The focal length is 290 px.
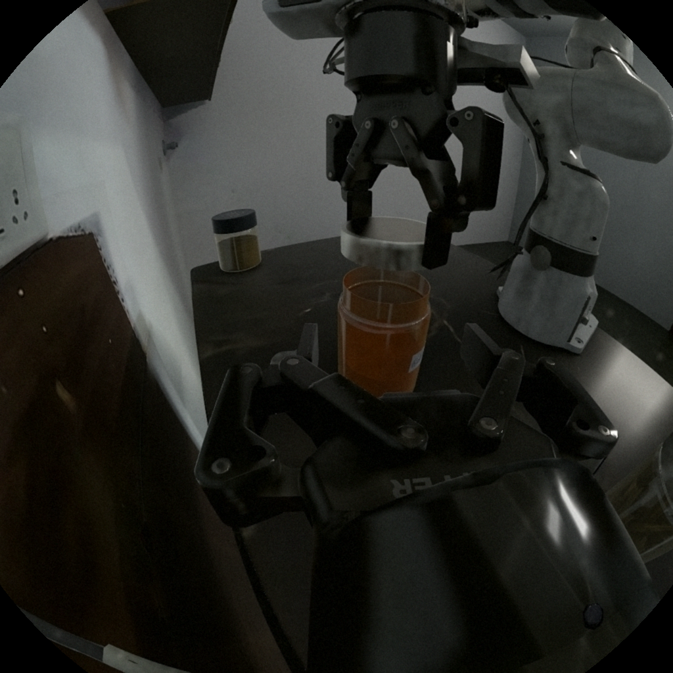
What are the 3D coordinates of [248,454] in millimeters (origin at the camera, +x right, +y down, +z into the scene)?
(-24, 33, 73)

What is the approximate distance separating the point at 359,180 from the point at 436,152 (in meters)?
0.075

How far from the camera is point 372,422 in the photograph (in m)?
0.077

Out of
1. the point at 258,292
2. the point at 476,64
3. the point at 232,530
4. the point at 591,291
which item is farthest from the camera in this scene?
the point at 232,530

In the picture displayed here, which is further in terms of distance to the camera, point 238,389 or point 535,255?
point 535,255

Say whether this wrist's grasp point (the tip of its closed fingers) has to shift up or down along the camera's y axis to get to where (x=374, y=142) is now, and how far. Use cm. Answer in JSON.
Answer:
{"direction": "up", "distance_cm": 12.9}

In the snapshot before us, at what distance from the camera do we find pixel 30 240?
0.539ft

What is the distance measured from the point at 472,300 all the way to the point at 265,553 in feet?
1.441

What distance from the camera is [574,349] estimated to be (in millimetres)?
313

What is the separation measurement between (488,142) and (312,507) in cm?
17.1

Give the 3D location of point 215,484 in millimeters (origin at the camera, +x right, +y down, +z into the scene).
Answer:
(-31, 37, 62)

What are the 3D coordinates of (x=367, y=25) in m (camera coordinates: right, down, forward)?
(0.017, -0.176, 0.094)

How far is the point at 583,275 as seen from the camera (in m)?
0.275

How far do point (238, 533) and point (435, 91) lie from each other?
1.039m

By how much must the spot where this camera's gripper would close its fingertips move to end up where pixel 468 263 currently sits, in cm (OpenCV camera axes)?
(25.0, -15.3, 39.0)

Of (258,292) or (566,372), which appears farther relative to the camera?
(258,292)

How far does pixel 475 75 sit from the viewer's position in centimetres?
14.4

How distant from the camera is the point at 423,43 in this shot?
0.308 feet

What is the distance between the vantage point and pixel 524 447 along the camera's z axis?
0.071 m

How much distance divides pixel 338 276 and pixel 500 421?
445 millimetres

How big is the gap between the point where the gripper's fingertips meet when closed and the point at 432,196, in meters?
0.084

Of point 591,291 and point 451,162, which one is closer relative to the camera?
point 451,162

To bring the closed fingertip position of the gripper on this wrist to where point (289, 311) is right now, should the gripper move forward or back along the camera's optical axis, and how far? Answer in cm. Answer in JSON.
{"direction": "forward", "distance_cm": 23.3}

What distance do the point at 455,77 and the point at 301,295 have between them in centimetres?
36.4

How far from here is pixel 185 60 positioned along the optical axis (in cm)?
61.3

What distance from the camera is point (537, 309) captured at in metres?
0.327

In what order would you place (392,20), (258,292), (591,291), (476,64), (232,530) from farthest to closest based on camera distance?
(232,530) > (258,292) > (591,291) > (476,64) > (392,20)
